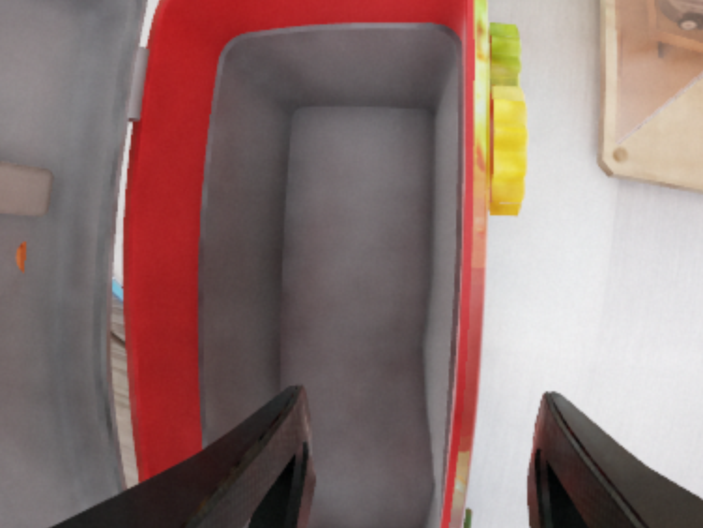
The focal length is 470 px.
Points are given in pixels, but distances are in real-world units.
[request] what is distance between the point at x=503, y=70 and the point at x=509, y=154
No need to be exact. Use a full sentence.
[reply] The distance of the point at x=503, y=70 from the point at x=509, y=154 is about 3 cm.
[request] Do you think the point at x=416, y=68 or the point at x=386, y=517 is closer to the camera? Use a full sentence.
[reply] Of the point at x=416, y=68 and the point at x=386, y=517, the lower depth value goes to the point at x=416, y=68.
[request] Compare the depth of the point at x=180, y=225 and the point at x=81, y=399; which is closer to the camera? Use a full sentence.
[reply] Comparing how far the point at x=180, y=225 and the point at x=81, y=399 are from the camera, the nearer is the point at x=81, y=399.
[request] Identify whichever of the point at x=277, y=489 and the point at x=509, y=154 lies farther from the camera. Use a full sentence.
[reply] Of the pair the point at x=277, y=489 and the point at x=509, y=154, the one farther out is the point at x=509, y=154.
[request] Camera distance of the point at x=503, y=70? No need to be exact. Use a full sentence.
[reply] Along the camera's viewing axis, the point at x=503, y=70 is 12 cm out.
